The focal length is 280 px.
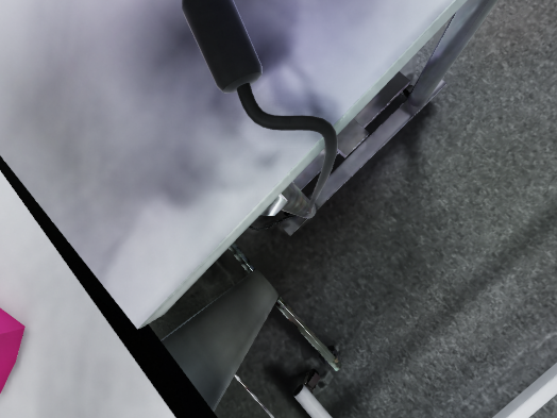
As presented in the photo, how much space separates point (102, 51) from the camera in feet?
0.493

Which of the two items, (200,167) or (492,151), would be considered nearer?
(200,167)

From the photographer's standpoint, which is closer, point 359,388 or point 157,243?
point 157,243

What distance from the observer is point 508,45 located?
0.804m

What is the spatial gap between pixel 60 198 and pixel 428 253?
880 mm

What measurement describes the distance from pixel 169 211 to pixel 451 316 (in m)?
0.909

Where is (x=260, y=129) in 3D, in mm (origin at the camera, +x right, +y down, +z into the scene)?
(-9, -39, 134)

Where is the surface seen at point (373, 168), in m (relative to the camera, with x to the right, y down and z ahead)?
(0.289, -0.126, 0.851)

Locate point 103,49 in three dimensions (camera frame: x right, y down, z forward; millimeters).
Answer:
(-99, -90, 150)

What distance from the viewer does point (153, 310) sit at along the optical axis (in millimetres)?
140

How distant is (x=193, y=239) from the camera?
13.8cm

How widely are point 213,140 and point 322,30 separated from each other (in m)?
0.076

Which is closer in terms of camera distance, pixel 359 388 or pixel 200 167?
pixel 200 167

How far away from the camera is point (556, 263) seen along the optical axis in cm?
77.1

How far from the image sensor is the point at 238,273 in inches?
35.64

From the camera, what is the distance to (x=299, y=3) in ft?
0.438

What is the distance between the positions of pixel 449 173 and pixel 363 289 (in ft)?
1.391

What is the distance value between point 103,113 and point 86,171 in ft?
0.110

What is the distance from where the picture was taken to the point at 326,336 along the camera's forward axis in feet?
2.810

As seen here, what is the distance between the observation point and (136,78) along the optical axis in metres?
0.146

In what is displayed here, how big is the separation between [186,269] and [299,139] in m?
0.084
